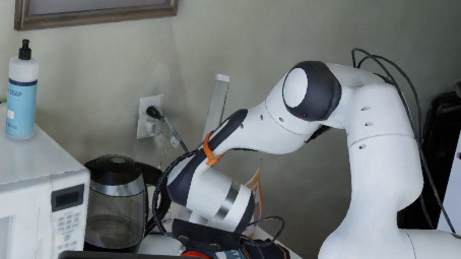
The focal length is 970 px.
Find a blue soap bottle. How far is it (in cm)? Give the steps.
Pixel: (20, 122)
Edge pixels: (18, 139), (24, 59)
Apparent span = √((24 − 18)² + (139 − 59)²) = 80 px
Real span ≈ 17.6 cm
Depth = focal length × real span / apparent span = 970 × 17.6 / 80 = 213.4 cm
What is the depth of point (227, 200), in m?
1.916
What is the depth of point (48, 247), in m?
1.952
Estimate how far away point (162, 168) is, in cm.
262.2
